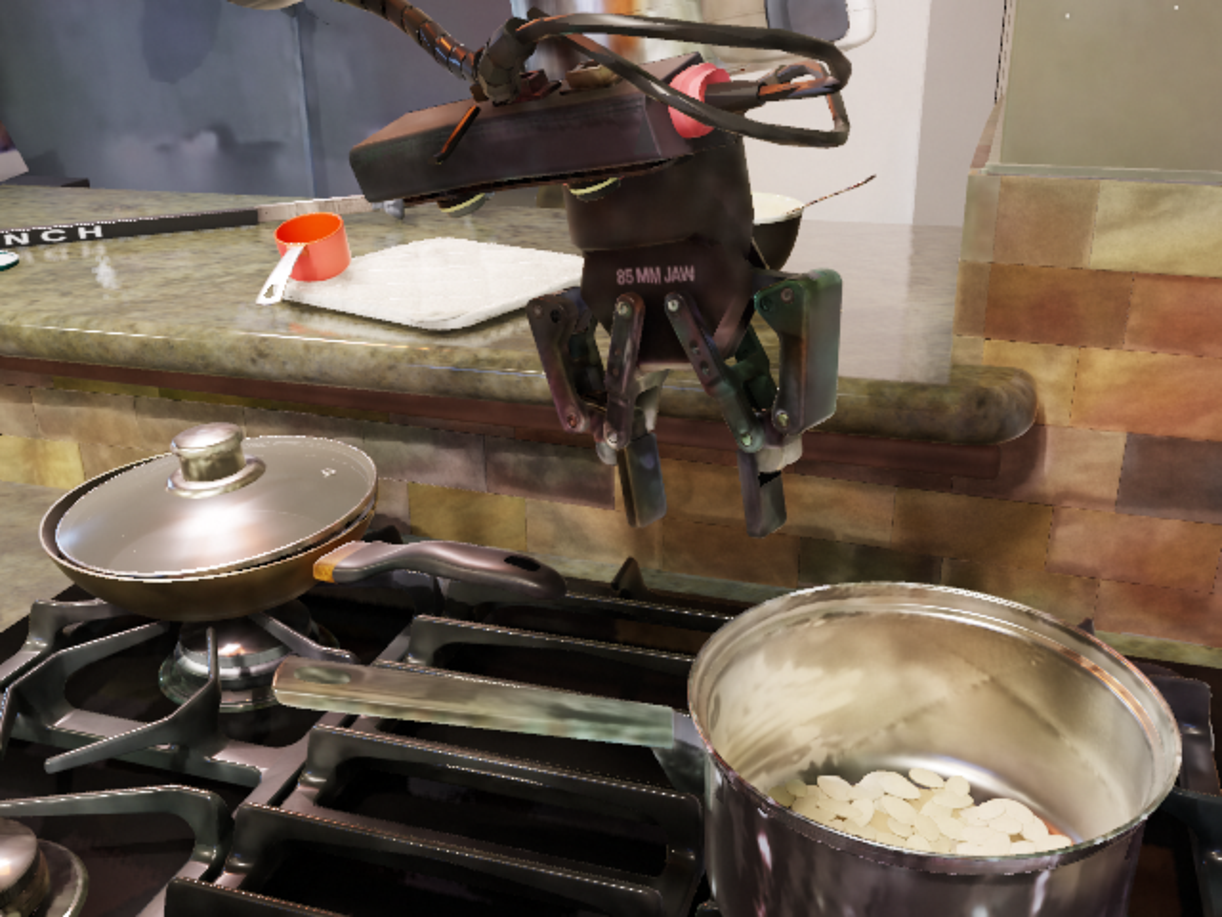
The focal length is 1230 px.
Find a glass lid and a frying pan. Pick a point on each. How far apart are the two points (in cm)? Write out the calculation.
Glass lid: pixel (256, 509), depth ≈ 71.6 cm
Frying pan: pixel (245, 589), depth ≈ 68.6 cm
Gap in the image plane ≈ 4.4 cm
Depth gap = 71.6 − 68.6 = 3.0 cm
Straight-line distance = √(gap in the image plane² + depth gap²) = √(4.4² + 3.0²) = 5.3 cm
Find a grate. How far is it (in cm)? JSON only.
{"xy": [56, 656], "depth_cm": 68.2}
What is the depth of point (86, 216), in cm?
126.1
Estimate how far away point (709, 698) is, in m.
0.491
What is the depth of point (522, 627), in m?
0.812
